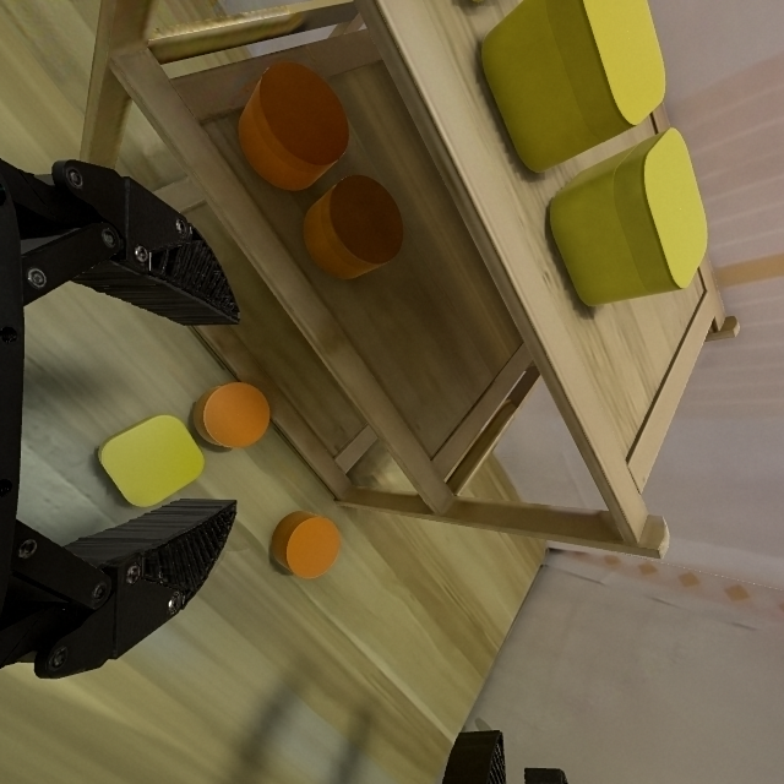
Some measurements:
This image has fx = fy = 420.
Q: Tell the distance of the fingers tips to the surface at (495, 328).
A) 48.0 cm B) 25.2 cm
A: B
Q: How far does the arm still need to advance before the fingertips are even with the orange round container at (252, 136)?
A) 4.8 cm B) 2.6 cm
A: B
Q: how far from the surface at (295, 82) are the gripper tips right now
A) 17.5 cm B) 9.3 cm C) 4.9 cm
A: A
Q: Figure out whether the surface at (648, 357) lies left or right of the hand.
A) right B) left
A: A
Q: what correction lines the end effector up with the orange round container at (252, 136)? horizontal and vertical
A) right 0.3 cm and up 14.5 cm B) right 0.3 cm and down 14.5 cm
A: A
Q: What's the along-axis gap between the gripper tips and the surface at (648, 357)?
A) 6.3 cm B) 3.1 cm C) 12.6 cm
A: A
